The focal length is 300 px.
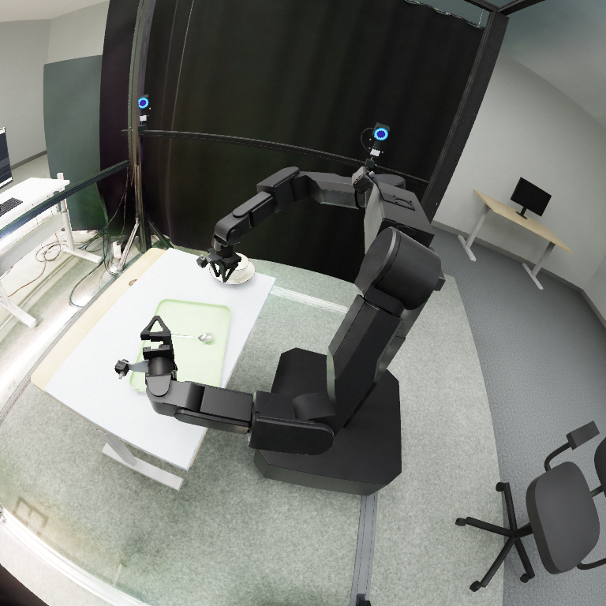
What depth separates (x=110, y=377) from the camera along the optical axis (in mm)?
723

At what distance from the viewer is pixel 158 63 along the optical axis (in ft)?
4.763

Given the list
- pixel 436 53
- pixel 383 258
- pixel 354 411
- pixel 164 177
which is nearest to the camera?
pixel 383 258

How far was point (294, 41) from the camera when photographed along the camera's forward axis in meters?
1.336

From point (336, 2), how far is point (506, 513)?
3133 mm

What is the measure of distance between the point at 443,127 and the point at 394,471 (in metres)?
1.928

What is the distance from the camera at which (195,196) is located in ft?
6.646

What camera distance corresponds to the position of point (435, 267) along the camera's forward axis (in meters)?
0.475

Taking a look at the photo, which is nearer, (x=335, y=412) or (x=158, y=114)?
(x=335, y=412)

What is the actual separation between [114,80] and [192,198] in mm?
1149

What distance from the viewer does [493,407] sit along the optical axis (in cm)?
172.0

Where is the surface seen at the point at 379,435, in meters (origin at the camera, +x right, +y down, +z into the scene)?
(0.327, 0.570, 1.175)

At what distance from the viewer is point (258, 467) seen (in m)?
1.146

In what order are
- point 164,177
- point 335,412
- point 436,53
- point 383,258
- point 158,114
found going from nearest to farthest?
point 383,258, point 335,412, point 436,53, point 158,114, point 164,177

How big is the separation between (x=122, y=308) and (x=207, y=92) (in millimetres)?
1494

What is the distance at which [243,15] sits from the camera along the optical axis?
121.3 centimetres

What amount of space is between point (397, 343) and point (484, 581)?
4.278 ft

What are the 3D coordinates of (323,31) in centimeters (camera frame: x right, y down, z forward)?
(12.0, -161.1, 127.0)

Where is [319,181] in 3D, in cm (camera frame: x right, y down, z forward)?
(5.2, -38.7, 90.6)

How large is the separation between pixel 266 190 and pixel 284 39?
4.141 ft

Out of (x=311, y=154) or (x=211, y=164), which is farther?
(x=211, y=164)

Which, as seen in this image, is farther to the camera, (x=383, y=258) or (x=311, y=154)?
(x=311, y=154)

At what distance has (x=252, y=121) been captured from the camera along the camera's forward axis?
65.57 inches
